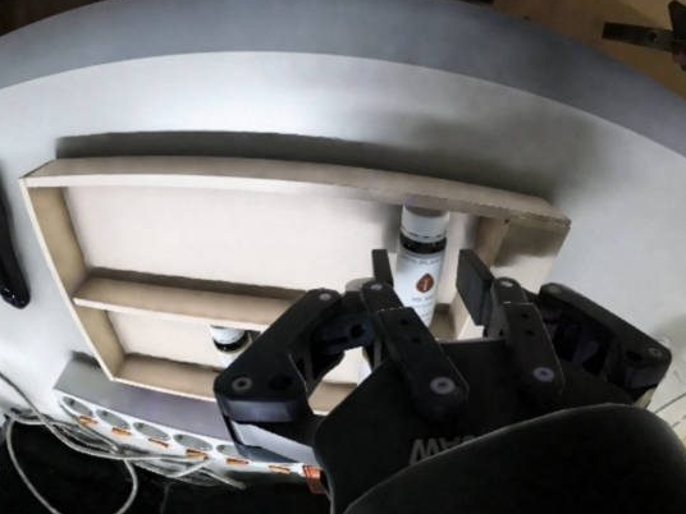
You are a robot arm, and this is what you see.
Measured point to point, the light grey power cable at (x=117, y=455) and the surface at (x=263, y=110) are 53 centimetres apart.
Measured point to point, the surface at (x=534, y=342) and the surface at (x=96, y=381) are 35 centimetres apart.
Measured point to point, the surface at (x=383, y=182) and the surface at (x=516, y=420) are 11 centimetres apart.
